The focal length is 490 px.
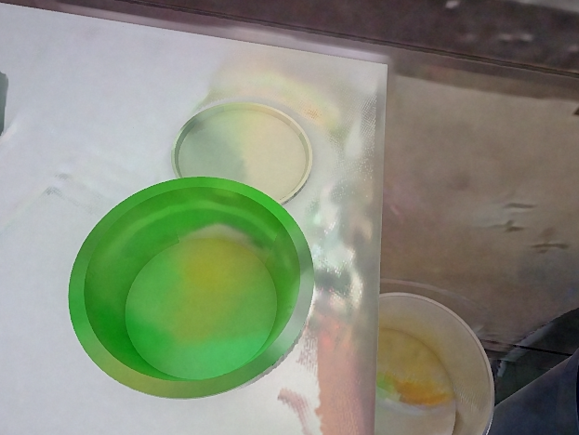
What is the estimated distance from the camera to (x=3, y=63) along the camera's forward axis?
50.3 cm

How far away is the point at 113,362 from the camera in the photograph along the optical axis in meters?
0.285

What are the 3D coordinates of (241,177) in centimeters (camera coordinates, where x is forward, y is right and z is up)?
(44.2, -4.3, 3.6)

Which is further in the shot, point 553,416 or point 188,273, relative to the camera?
point 553,416

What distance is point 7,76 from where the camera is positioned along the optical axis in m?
0.494

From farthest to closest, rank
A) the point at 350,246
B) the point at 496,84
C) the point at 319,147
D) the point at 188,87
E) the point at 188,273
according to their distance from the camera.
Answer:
the point at 496,84, the point at 188,87, the point at 319,147, the point at 350,246, the point at 188,273

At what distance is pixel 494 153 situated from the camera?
0.632 metres

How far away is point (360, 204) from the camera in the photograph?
0.437 metres

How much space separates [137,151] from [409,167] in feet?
1.257

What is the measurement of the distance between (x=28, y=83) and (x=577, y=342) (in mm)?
1167

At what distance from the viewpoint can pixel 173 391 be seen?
10.95 inches

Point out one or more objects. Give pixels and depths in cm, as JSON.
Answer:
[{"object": "green bowl", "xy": [151, 272], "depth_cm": 36.9}]

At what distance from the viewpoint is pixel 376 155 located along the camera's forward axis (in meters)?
0.469

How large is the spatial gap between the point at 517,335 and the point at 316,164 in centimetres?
88.1

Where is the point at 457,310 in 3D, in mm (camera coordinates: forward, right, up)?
(1053, 365, -202)

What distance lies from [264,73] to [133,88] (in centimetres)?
13.3

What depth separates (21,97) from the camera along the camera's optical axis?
1.577ft

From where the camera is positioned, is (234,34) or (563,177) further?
(563,177)
